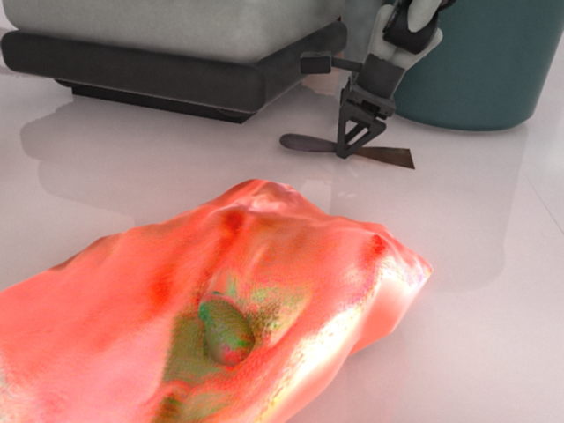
Of point column 376, row 337 and point column 524, row 19, which sits deeper in the scene?
=> point column 524, row 19
Along the viewing direction, how far away is the scraper seen at column 396, row 155? In centimeters, please. Leave out the unit.
=> 78
Judging from the image, how far is the scraper seen at column 396, row 155 from point column 484, row 174? In centimeters, please. Leave out the unit.
=> 13
